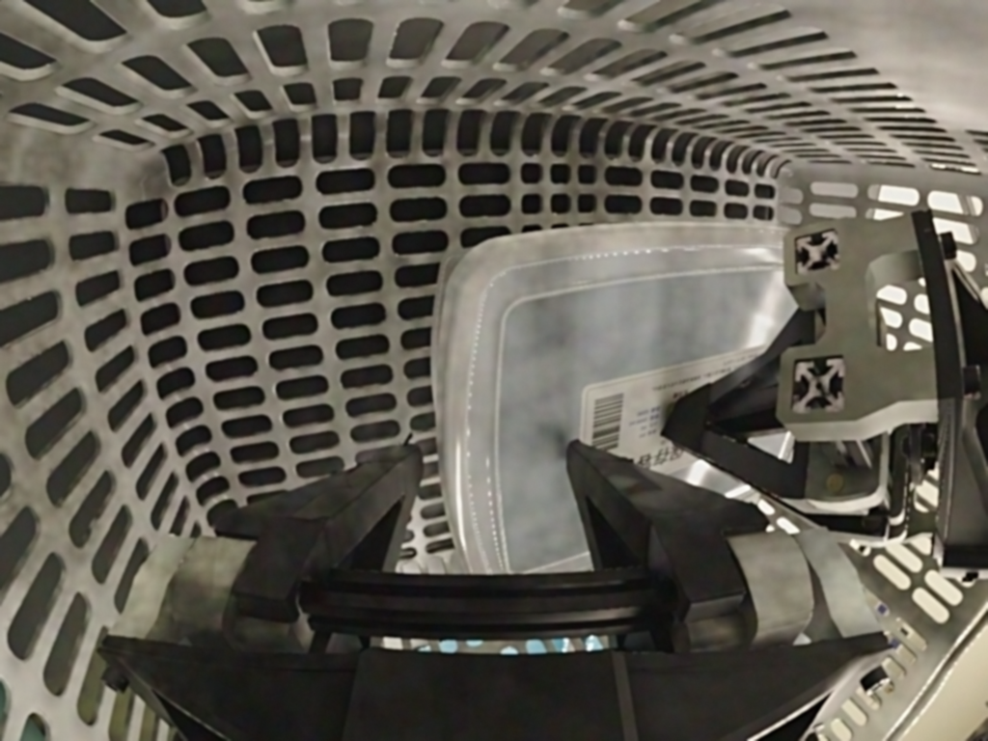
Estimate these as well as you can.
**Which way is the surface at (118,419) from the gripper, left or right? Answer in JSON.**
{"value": "left"}

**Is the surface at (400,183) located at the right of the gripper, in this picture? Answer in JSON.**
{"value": false}

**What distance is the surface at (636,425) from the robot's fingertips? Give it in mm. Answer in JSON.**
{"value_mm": 54}

